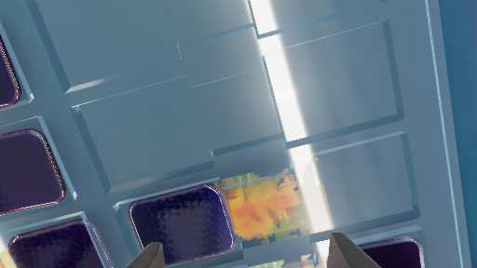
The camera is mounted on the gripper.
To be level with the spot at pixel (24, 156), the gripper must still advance 6.0cm.
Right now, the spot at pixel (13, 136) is 10.8cm from the gripper tips.
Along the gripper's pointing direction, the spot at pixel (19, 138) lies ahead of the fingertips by 6.1cm.
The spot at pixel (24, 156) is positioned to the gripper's left.
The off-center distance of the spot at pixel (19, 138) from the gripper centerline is 8.7cm to the left.
